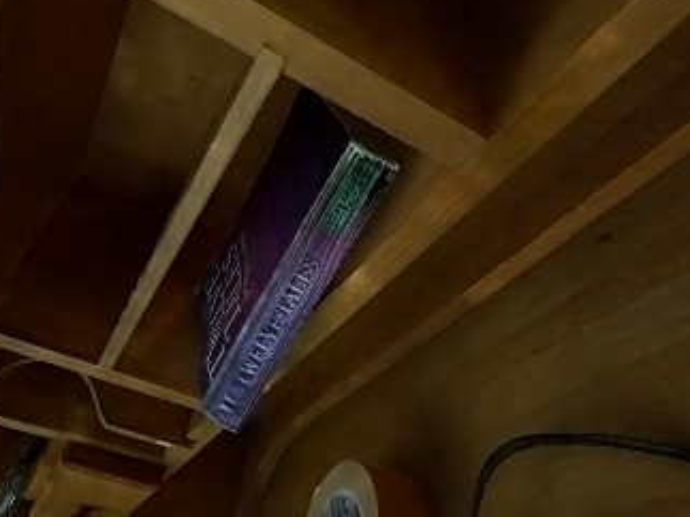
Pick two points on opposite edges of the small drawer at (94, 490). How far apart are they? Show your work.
Physical size ≈ 8.2 cm
Endpoints: (47, 478), (140, 503)
Size in pixels = sqrt((140 - 47)^2 + (503 - 478)^2) = 96 px
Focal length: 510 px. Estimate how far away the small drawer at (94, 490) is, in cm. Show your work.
Distance = focal length * physical size / size in pixels = 510 * 8.2 / 96 = 43.6 cm
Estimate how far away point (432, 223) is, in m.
0.21
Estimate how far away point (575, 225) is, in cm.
33.9
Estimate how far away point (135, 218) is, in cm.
39.9
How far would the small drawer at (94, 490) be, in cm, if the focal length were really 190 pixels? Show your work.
Distance = focal length * physical size / size in pixels = 190 * 8.2 / 96 = 16.2 cm
